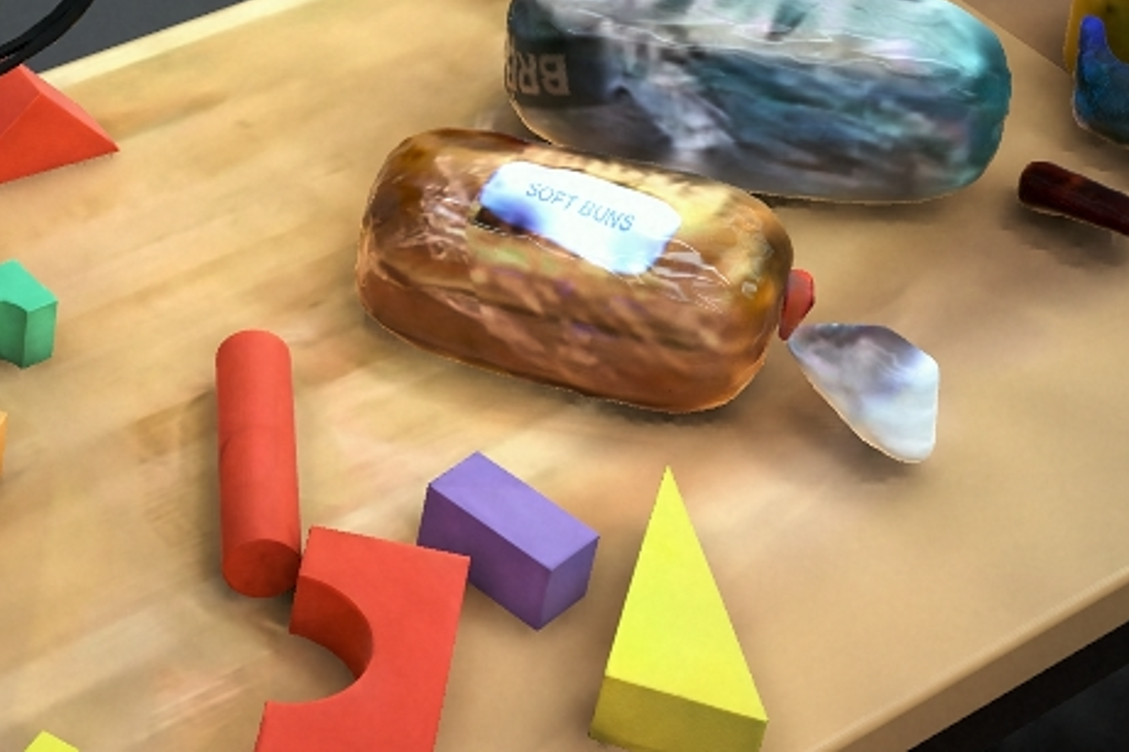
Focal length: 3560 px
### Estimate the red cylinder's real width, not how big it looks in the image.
Roughly 0.04m

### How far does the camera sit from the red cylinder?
Roughly 1.62m

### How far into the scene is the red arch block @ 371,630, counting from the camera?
Roughly 1.56m

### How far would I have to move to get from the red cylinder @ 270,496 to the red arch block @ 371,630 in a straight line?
Roughly 0.09m

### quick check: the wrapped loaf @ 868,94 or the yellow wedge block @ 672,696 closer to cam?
The yellow wedge block

